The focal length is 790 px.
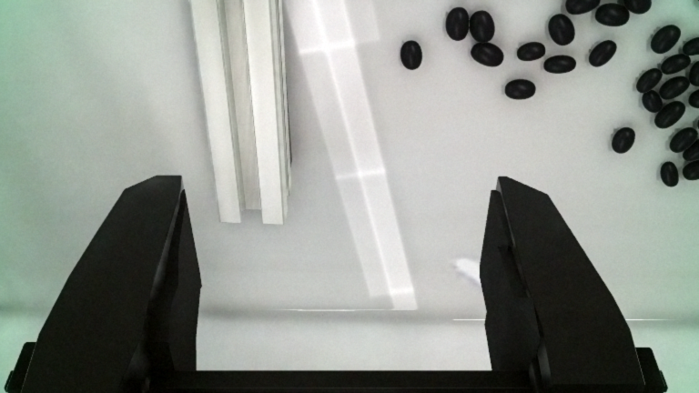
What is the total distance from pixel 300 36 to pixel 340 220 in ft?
0.229

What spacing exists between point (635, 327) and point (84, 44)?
0.695 feet

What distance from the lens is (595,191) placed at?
25.3 cm

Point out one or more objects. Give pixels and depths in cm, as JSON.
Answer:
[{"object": "black bean", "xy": [688, 135], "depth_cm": 23.2}, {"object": "silver aluminium profile bar", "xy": [238, 119], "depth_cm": 21.6}]

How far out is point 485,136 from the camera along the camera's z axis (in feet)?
0.789

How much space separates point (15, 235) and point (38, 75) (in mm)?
70

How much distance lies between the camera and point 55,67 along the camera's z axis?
23.1 centimetres

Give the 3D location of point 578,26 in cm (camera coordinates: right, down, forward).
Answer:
(6.2, -4.6, 21.5)

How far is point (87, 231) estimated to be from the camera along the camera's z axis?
0.897 ft

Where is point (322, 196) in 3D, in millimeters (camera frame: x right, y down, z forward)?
(-9, 0, 259)

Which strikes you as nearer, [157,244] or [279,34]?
[157,244]

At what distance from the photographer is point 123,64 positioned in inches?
9.01

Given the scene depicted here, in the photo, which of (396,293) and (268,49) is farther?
(396,293)

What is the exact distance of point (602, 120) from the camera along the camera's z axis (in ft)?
0.770

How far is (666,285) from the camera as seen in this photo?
279mm

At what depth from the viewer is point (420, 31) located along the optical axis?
8.58 inches

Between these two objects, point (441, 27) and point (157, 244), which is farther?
point (441, 27)

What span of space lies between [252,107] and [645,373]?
123 mm
